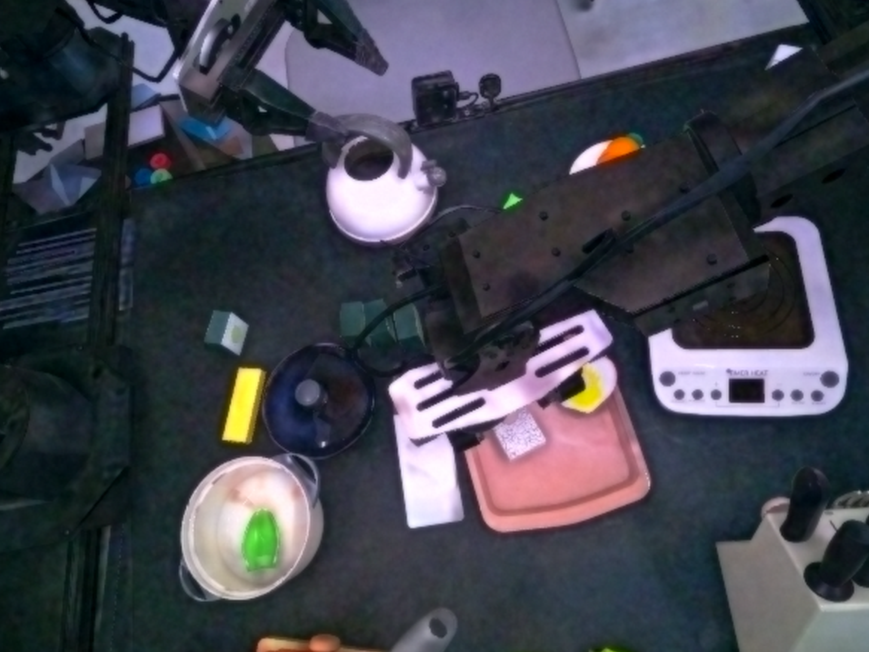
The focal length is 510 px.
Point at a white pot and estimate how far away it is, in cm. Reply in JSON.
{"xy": [207, 557], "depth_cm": 45.6}
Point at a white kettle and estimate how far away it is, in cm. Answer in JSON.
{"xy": [371, 166], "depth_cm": 60.2}
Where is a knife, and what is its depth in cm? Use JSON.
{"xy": [805, 500], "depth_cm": 29.0}
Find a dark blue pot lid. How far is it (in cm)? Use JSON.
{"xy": [310, 414], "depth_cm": 50.4}
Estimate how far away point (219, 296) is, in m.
0.585
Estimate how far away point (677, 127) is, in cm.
55.3
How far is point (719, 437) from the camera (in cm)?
44.9
